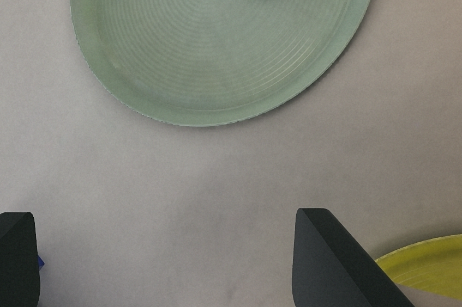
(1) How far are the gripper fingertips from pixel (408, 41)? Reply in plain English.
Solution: 186 mm.
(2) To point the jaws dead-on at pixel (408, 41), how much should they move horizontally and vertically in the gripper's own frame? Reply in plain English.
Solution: Move 123 mm right and 47 mm up.
